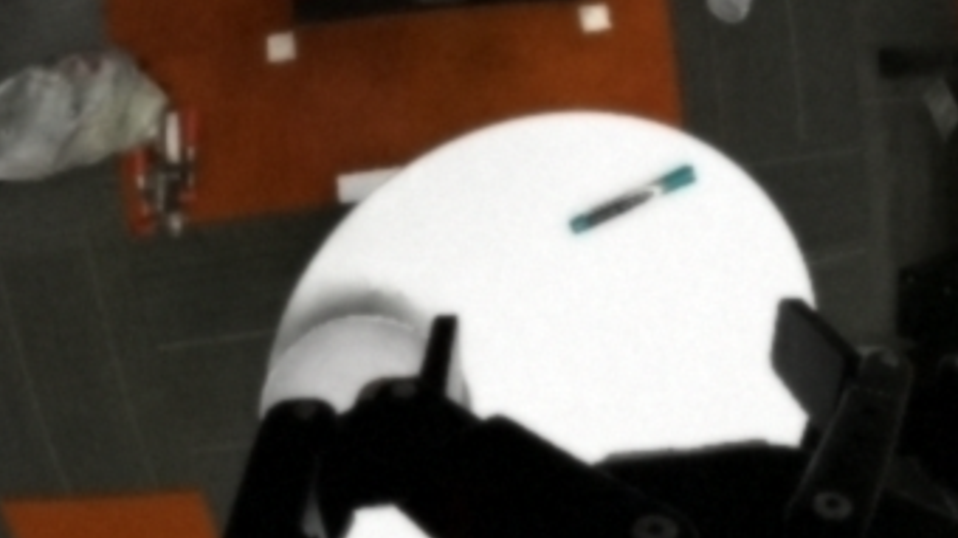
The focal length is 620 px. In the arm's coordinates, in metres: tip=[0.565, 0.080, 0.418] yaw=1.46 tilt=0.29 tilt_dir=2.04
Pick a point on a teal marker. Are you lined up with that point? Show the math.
Teal marker: at (615, 204)
Going straight down, the gripper lands at: (437, 202)
Gap right in the picture ≈ 0.157 m
Gap up in the picture ≈ -0.006 m
Picture right, in the arm's axes = (cos(yaw), sin(yaw)) = (cos(1.46), sin(1.46)) = (0.111, 0.994)
Picture up, in the arm's axes = (-sin(yaw), cos(yaw)) = (-0.994, 0.111)
Move = gap right × picture right + gap up × picture up = 0.157 × (0.111, 0.994) + (-0.006) × (-0.994, 0.111) = (0.023, 0.155) m
Goal = tip + move = (0.565, 0.080) + (0.023, 0.155) = (0.588, 0.235) m
Length of the move = √(0.023² + 0.155²) = 0.157 m
Lined up (within 0.02 m)? 0.157 ≥ 0.02, so no
